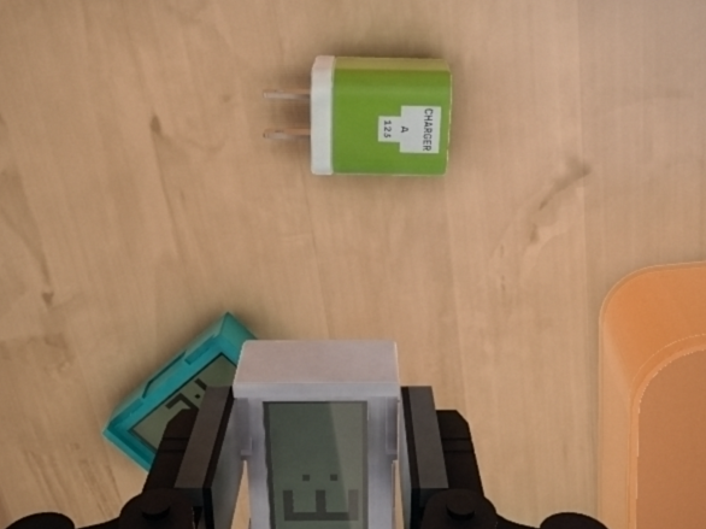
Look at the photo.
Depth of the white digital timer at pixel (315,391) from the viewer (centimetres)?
Roughly 17.2 centimetres.
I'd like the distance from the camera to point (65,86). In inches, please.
Roughly 11.0 inches.
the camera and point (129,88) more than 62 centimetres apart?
Nope.
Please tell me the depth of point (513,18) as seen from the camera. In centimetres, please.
Roughly 26.7 centimetres.
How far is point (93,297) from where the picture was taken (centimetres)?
Roughly 31.0 centimetres.
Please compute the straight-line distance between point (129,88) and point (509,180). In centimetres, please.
Roughly 12.9 centimetres.
